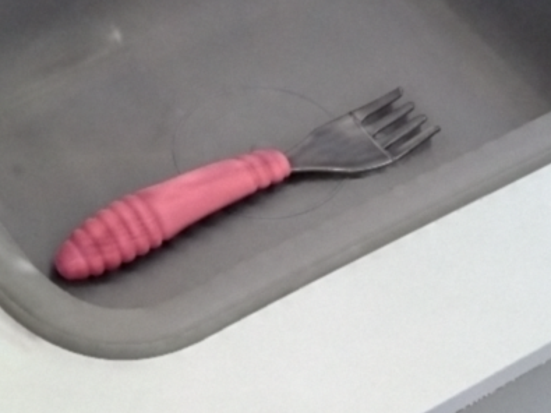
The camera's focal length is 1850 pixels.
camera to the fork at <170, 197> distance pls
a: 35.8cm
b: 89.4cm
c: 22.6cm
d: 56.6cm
d
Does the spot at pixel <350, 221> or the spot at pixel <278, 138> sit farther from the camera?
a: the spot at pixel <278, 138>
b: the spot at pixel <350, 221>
a
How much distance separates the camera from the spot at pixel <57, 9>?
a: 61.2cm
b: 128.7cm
a
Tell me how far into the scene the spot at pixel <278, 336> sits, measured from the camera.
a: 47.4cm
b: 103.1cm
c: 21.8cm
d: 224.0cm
a
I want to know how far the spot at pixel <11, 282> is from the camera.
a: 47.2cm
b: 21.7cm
a
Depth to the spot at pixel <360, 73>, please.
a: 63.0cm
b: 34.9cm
a
